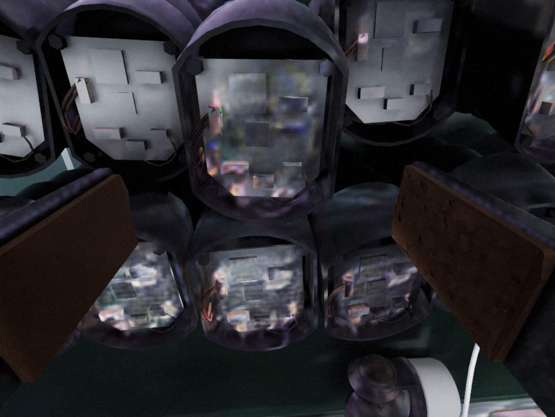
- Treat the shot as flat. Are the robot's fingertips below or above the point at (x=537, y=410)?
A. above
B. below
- A. above
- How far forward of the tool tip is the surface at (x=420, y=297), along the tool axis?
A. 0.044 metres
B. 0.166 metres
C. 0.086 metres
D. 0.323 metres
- A. 0.044 metres
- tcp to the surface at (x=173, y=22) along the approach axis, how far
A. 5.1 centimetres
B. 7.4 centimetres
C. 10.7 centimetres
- B. 7.4 centimetres
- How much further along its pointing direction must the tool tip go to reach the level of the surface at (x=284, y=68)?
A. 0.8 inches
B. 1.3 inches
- B. 1.3 inches
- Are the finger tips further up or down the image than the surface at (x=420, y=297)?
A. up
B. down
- A. up
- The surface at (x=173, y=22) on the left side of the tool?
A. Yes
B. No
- A. Yes
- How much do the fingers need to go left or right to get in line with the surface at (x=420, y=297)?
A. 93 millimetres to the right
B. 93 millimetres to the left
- A. 93 millimetres to the right
